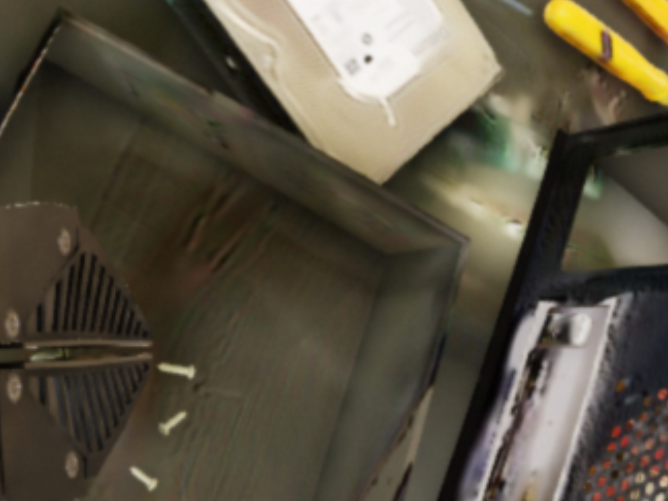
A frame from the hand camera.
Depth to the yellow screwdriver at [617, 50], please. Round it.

Maybe 39 cm.

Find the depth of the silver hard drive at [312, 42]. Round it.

The camera is 29 cm from the silver hard drive at [312, 42].

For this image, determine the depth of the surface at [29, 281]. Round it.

Around 15 cm.

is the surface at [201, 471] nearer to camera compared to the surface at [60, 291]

No.

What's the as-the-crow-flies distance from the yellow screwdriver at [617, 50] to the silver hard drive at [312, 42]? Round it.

Just about 18 cm.

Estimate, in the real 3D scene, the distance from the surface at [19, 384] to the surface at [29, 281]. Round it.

About 2 cm apart.

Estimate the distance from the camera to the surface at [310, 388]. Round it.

It's roughly 29 cm from the lens.

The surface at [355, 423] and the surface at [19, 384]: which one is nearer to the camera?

That's the surface at [19, 384].

